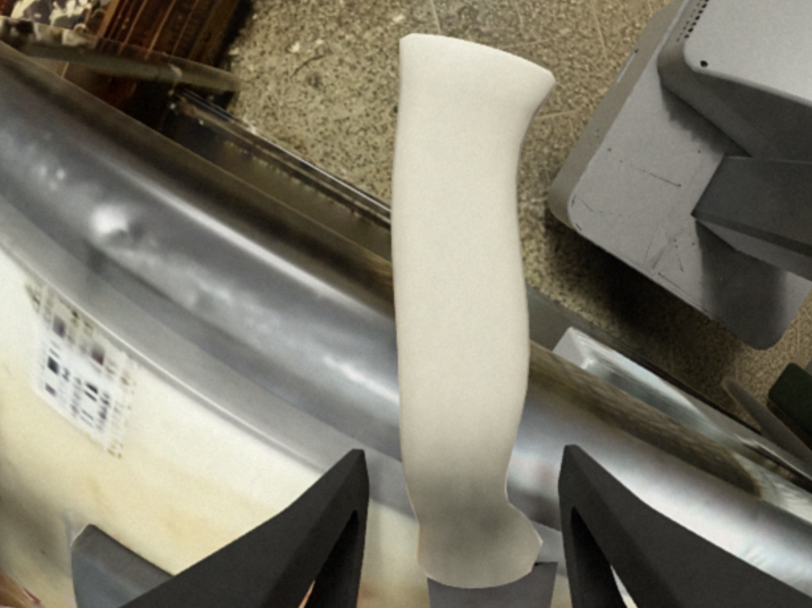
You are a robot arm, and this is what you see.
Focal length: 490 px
> How far must the fingertips go to be at the surface at (81, 132), in inches?
6.0 inches
> From the hand camera, give the surface at (64, 226)'s vertical offset from the gripper centerline. Report lengths in inches.
2.2 inches up
> For the surface at (185, 274), what's the left/right correction for the gripper, in inches?
3.1 inches to the left
> What is the lateral distance, with direction, from the gripper tips to the surface at (64, 226), in inches?
5.1 inches to the left
> Teleop check — nudging the hand 2.5 inches forward, would it still be short of the surface at (185, 274)?
no
> What's the forward offset of the surface at (64, 226) from the fingertips along the tool axis, in inches?
1.3 inches
